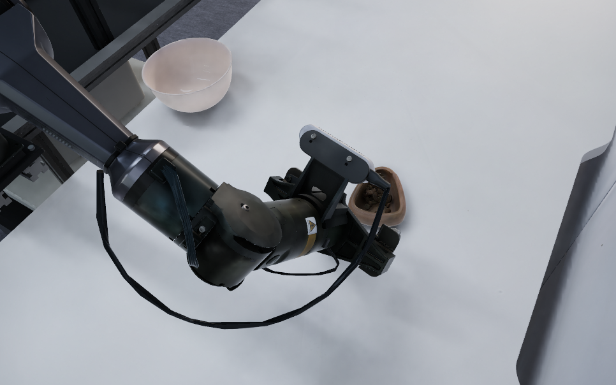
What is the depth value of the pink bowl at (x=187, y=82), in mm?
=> 832 mm
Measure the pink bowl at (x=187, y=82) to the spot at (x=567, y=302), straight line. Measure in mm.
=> 673 mm
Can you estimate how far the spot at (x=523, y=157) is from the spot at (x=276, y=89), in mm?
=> 412 mm
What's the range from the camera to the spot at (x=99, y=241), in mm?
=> 654 mm
